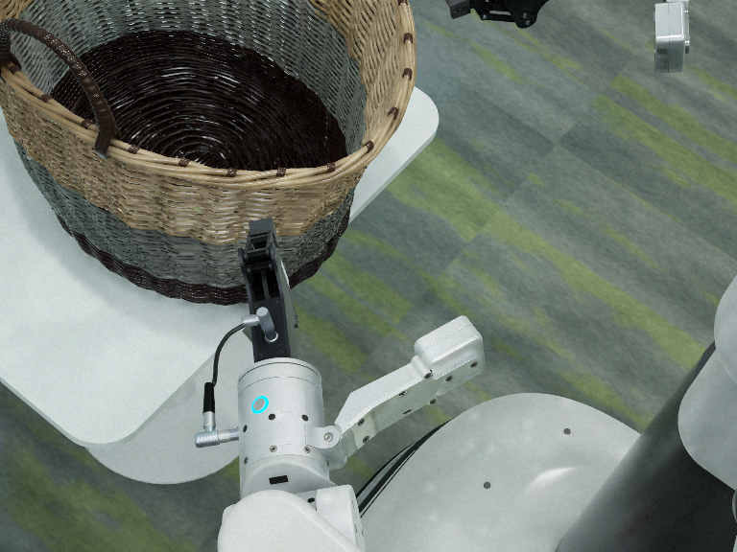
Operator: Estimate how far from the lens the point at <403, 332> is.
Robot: It's roughly 6.2 feet from the lens.
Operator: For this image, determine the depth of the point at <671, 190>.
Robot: Approximately 6.9 feet.
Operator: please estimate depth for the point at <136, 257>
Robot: That's 3.7 feet.
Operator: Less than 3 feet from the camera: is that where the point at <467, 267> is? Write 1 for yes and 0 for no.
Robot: 0
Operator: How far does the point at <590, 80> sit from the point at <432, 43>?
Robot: I get 1.0 feet.
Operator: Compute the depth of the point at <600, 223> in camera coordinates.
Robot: 6.7 feet from the camera.
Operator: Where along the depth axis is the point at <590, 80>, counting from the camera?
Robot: I'd estimate 7.3 feet.
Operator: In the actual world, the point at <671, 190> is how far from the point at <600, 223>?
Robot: Approximately 0.5 feet.
